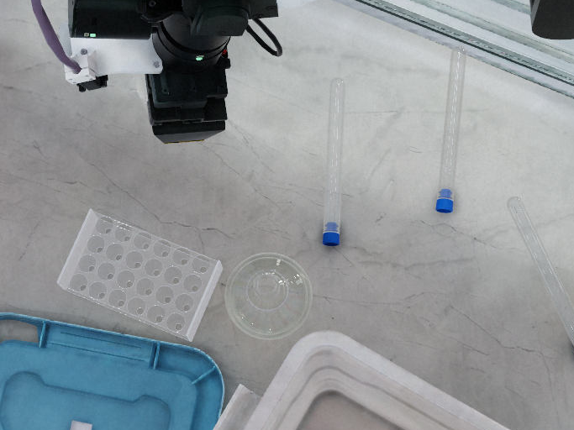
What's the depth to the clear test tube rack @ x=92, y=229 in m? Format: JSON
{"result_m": 1.24}
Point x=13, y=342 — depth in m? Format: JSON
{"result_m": 1.24}
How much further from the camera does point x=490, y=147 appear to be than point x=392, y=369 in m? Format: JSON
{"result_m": 0.22}
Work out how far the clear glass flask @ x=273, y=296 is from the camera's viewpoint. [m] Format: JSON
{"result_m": 1.17}
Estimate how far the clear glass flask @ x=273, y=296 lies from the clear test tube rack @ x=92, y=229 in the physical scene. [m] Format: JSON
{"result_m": 0.19}
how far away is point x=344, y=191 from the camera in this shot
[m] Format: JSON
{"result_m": 1.27}
